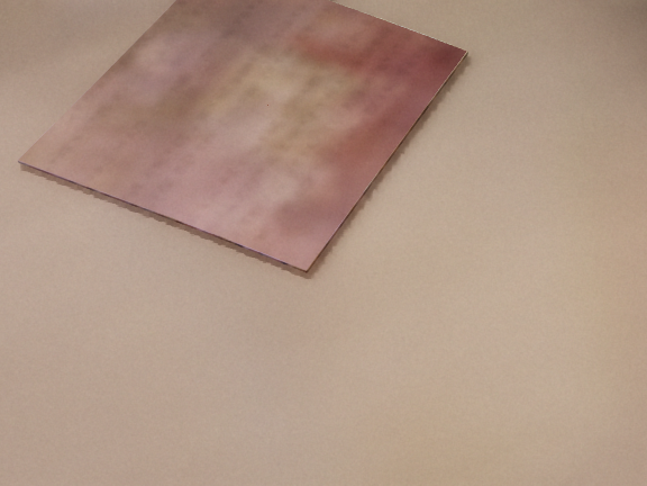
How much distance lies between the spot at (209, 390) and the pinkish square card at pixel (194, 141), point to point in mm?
66 millimeters
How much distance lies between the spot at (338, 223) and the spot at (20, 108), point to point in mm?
87 millimeters
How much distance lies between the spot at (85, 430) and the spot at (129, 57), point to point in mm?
101 millimeters
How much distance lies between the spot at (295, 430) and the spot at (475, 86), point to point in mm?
92 millimeters
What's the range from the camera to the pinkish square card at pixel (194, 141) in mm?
399 millimeters
